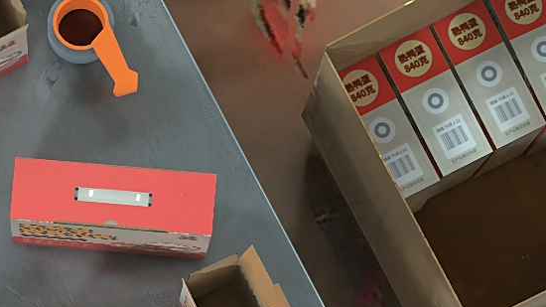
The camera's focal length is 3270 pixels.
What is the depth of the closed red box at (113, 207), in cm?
445.6
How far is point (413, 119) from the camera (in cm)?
495.9
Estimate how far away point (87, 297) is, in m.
4.69
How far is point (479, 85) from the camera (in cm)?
496.1
